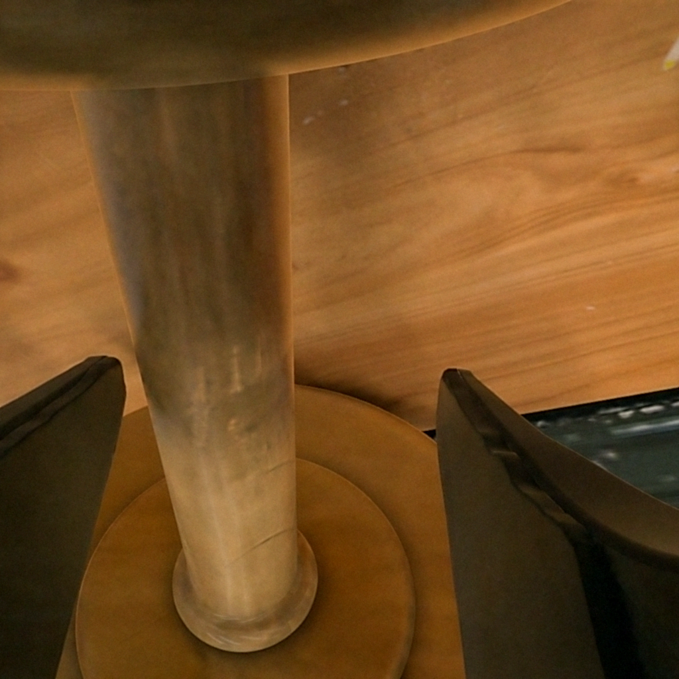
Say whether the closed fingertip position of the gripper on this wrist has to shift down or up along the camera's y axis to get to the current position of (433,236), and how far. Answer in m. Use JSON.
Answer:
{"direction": "up", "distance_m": 0.029}

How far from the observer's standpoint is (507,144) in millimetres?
173

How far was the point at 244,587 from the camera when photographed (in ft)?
0.573

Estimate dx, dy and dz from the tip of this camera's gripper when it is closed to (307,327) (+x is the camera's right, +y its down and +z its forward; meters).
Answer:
(0.001, -0.006, 0.096)

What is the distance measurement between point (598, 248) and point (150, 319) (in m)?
0.118

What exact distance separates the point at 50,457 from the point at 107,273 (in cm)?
13.5

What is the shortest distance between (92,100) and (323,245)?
4.76 inches

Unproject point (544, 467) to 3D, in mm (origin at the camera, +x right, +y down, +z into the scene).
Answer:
(24, 15, 94)

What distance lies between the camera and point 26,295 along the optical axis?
0.256 m

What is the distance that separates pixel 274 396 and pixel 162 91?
2.36 inches

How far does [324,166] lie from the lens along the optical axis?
0.188 metres

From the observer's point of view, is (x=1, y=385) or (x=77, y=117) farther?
(x=1, y=385)

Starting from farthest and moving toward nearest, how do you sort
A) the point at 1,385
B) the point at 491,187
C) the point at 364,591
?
the point at 1,385, the point at 364,591, the point at 491,187

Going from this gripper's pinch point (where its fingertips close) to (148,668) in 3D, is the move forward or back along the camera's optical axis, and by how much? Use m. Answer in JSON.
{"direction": "forward", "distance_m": 0.048}

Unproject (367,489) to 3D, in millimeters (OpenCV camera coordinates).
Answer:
(8, 44, 231)

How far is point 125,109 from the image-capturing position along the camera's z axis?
8.9cm

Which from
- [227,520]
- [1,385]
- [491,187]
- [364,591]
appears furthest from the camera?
[1,385]

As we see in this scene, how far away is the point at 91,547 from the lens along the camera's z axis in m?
0.216

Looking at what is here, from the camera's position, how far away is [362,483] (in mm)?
232

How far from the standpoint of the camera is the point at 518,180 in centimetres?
17.9

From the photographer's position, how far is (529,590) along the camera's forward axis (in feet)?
0.290

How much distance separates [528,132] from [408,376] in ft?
0.313

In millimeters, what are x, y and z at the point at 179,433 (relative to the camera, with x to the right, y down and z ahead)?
(-27, 16, 134)

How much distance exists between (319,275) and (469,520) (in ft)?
0.362

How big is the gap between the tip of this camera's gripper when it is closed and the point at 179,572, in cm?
8.1

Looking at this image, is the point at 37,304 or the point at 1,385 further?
the point at 1,385

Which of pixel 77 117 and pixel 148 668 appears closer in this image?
pixel 77 117
